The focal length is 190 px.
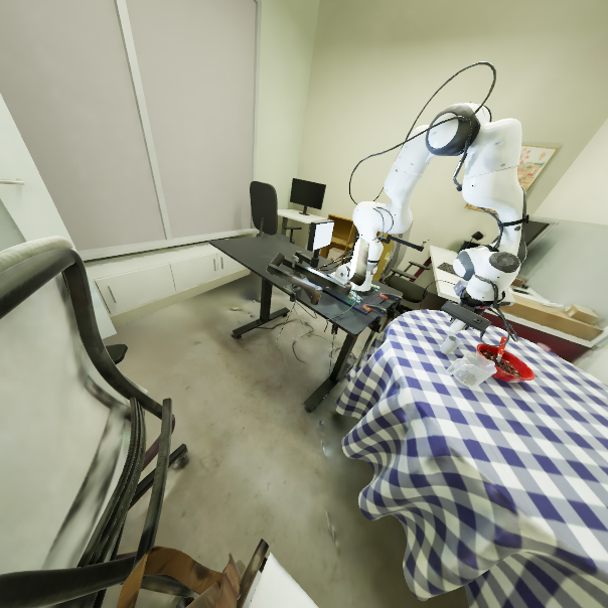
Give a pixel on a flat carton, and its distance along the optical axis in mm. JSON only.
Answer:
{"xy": [537, 311], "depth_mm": 1128}

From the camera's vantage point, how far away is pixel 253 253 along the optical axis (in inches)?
49.76

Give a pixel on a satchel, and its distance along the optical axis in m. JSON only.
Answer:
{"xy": [164, 559], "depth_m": 0.330}

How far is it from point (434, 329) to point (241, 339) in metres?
1.359

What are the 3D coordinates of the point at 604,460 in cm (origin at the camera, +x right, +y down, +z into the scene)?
(76.4, 40.3, 49.3)

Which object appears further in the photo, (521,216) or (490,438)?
(521,216)

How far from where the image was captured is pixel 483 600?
521mm

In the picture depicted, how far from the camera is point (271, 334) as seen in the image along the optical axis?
171.0cm

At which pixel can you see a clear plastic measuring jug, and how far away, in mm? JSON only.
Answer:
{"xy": [474, 368], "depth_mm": 580}

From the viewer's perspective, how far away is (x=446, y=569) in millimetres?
477

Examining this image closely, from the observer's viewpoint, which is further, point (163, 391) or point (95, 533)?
point (163, 391)

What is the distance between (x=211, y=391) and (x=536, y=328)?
2.001m

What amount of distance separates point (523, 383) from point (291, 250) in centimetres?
136.6

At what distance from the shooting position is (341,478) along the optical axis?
945 mm

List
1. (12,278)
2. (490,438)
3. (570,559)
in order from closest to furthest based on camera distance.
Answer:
1. (12,278)
2. (570,559)
3. (490,438)

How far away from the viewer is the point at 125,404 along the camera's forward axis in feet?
1.762

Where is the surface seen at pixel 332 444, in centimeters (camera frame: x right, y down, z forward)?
(15.3, 80.3, 106.5)

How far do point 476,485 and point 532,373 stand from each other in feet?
1.532

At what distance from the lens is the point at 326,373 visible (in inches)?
57.58

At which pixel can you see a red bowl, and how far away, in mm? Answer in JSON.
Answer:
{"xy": [498, 374], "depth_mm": 648}

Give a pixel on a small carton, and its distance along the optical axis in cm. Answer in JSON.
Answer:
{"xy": [577, 313], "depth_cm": 109.3}

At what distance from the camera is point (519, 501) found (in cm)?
38.3
